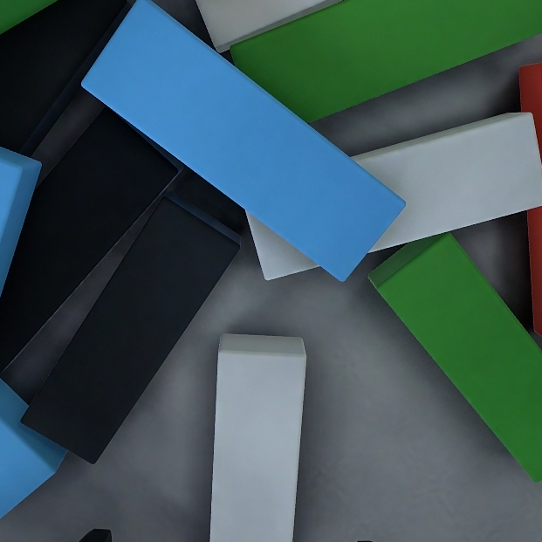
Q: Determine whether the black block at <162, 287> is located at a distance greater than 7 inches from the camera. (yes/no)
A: no
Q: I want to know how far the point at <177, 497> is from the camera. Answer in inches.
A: 5.3 inches
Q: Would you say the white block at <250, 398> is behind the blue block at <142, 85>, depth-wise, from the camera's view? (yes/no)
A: yes
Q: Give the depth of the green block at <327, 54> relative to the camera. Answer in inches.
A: 4.1 inches
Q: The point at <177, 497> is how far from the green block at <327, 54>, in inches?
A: 3.7 inches
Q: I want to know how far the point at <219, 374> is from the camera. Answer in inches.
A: 4.6 inches
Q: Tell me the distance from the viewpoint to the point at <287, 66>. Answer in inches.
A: 4.1 inches
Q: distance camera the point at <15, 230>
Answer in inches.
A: 4.2 inches
